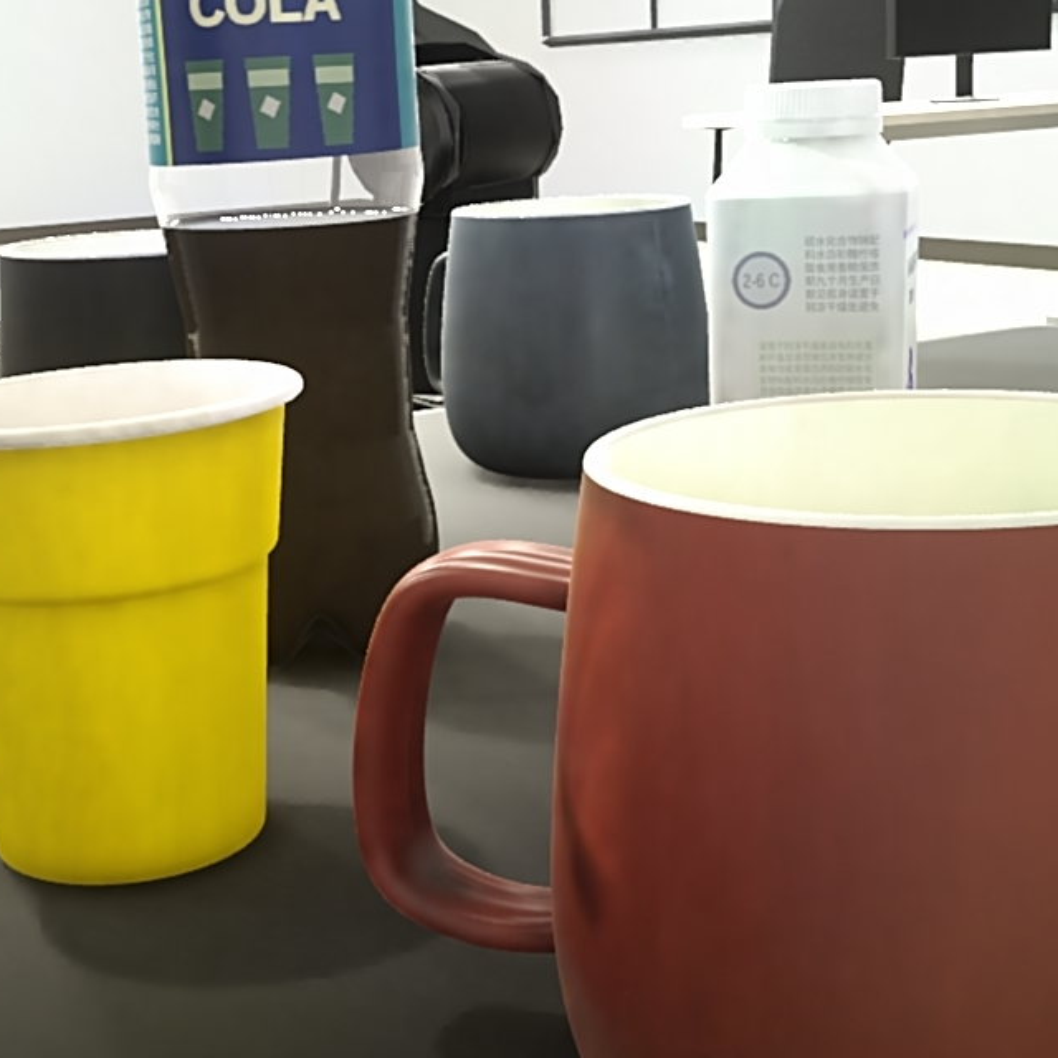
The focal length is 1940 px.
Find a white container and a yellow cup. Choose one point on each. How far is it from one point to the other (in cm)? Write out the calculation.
White container: at (805, 276), depth ≈ 53.1 cm
Yellow cup: at (134, 599), depth ≈ 32.0 cm
Offset in the image plane ≈ 17.0 cm
Depth offset = 53.1 − 32.0 = 21.1 cm
Straight-line distance = √(offset in the image plane² + depth offset²) = √(17.0² + 21.1²) = 27.1 cm
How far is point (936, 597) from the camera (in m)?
0.19
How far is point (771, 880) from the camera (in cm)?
20.3
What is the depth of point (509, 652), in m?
0.46
